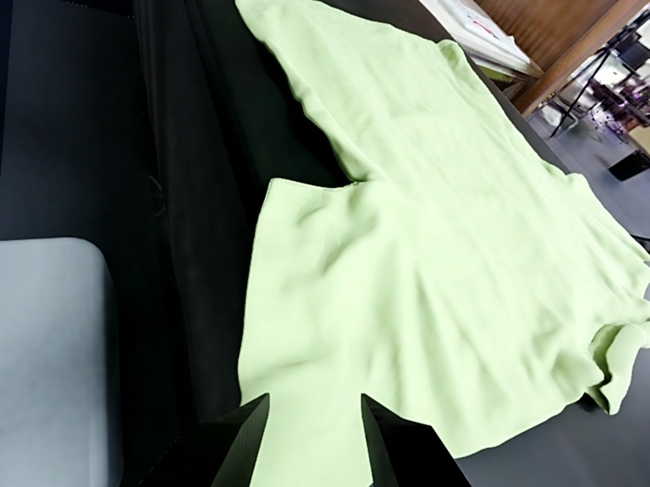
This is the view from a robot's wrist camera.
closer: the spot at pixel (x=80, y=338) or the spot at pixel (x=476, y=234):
The spot at pixel (x=476, y=234).
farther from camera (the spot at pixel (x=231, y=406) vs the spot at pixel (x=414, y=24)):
The spot at pixel (x=414, y=24).
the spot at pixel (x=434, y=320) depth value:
18.9 centimeters.
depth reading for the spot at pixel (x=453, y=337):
19.4 centimeters.
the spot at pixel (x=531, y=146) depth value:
50.1 centimeters.
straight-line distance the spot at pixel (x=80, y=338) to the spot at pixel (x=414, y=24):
85.3 centimeters.
